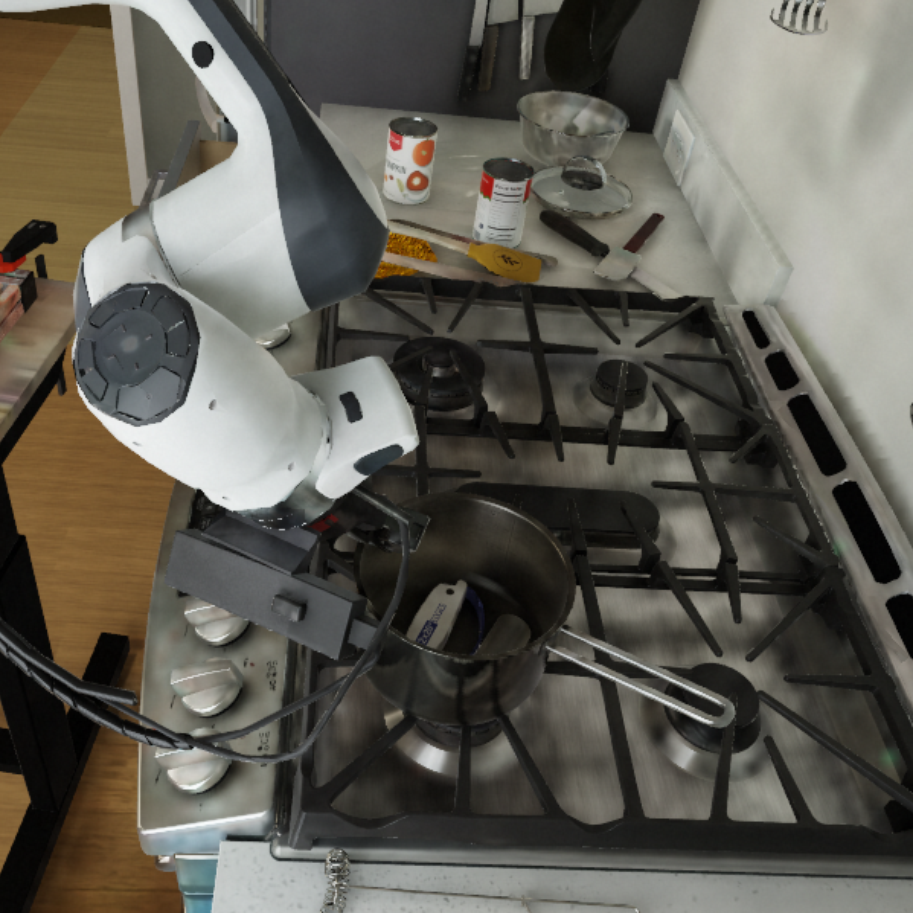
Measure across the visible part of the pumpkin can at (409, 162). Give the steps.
Physical span ≈ 13.2 cm
Opposite edges: (405, 205), (414, 117)
Apparent span = √((414 − 405)² + (205 − 117)²) = 88 px
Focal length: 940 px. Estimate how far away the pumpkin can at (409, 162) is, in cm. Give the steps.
Depth = focal length × physical span ÷ apparent span = 940 × 13.2 ÷ 88 = 141.0 cm
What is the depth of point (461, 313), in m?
1.183
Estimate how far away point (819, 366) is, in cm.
115.0
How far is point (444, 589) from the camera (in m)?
0.820
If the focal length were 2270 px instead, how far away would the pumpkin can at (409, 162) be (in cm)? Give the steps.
Depth = focal length × physical span ÷ apparent span = 2270 × 13.2 ÷ 88 = 340.5 cm
